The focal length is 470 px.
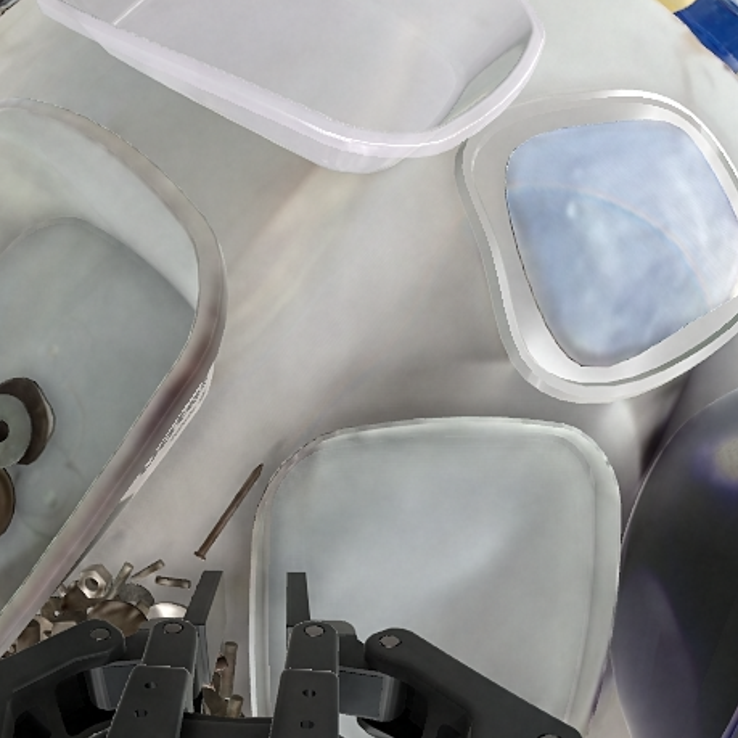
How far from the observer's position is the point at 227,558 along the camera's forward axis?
0.508 feet

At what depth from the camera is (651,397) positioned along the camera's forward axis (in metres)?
0.20

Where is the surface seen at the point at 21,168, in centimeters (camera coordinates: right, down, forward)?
(-11.7, -7.7, 12.5)

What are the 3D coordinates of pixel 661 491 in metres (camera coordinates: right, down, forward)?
(0.121, 0.044, 0.164)

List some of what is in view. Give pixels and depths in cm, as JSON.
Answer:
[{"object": "dark brown washer", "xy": [42, 423], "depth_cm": 13.8}]

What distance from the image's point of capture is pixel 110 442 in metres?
0.14

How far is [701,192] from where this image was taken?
0.775 feet

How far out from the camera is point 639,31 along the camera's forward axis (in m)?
0.26

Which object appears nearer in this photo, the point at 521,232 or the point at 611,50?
the point at 521,232

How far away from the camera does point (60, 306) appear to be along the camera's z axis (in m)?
0.15

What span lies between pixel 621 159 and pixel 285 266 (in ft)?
0.64

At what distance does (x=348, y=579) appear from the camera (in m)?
0.16

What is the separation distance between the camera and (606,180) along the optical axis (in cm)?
21.5

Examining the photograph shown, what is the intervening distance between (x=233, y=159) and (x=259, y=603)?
17.3 cm

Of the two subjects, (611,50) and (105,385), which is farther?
(611,50)

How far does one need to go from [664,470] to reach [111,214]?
23.5 centimetres

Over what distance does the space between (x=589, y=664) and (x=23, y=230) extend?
0.31 m

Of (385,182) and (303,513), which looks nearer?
(303,513)
